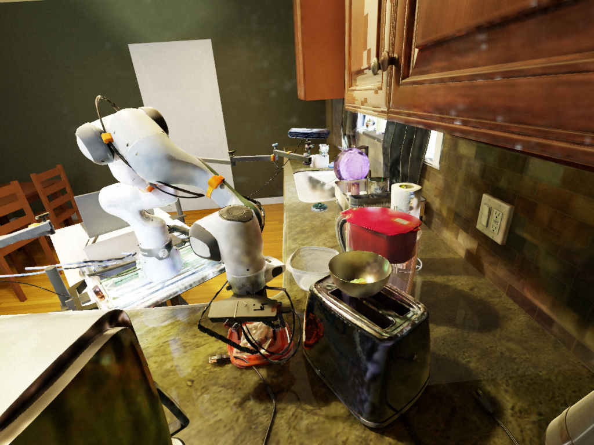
<question>Tell me the distance between the purple round dish seen at [350, 155] and the steel bowl seen at [377, 269]. I need it in centimetres.</question>
<answer>101.7</answer>
<question>how far past the steel bowl seen at [377, 269] is the purple round dish seen at [350, 155], depth-wise
I need it in centimetres.</question>
<answer>90.4</answer>
<question>Measure the straight-line distance from the spot at pixel [507, 274] to the spot at pixel [108, 312]. I need it in centimetres.</question>
<answer>93.7</answer>
<question>Let me know the depth of the spot at pixel [361, 188]. I need it in centimetres.</question>
<answer>151.3</answer>
<question>I'm wondering how far the spot at pixel [557, 102] is from the spot at pixel [500, 104]. I need it in centimetres.</question>
<answer>5.5</answer>
<question>Of the spot at pixel [109, 326] and the spot at pixel [557, 102], which is a longer way from the camera?</question>
<answer>spot at pixel [109, 326]</answer>
<question>Tell me the distance between the camera and the spot at pixel [448, 197]. I need it in centimetres.</question>
<answer>106.3</answer>
